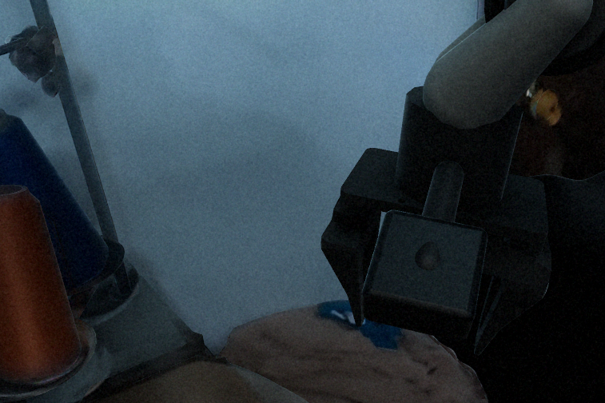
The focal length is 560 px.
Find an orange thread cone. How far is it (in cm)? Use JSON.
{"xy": [8, 213], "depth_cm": 47.6}
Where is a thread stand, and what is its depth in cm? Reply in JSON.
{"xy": [34, 56], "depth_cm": 60.1}
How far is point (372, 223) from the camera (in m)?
0.322
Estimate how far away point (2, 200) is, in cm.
47.6
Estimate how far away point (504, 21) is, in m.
0.221
